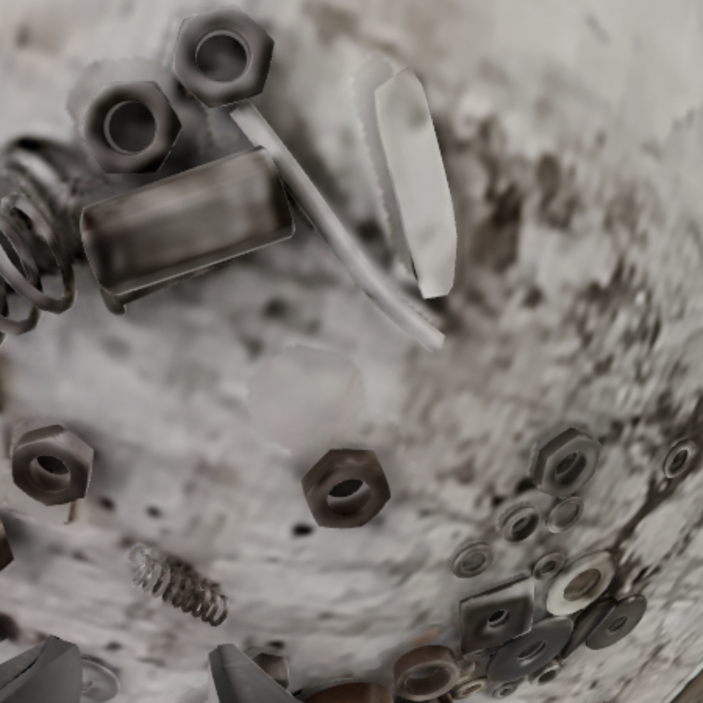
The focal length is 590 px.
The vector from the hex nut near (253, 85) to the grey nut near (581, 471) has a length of 0.097 m.
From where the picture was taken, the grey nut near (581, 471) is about 0.118 m away.
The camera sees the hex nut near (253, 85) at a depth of 0.074 m.
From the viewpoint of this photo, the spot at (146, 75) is 0.075 m away.
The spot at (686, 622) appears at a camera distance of 0.169 m.
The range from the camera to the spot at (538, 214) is 0.099 m.
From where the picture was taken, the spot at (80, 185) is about 0.079 m away.
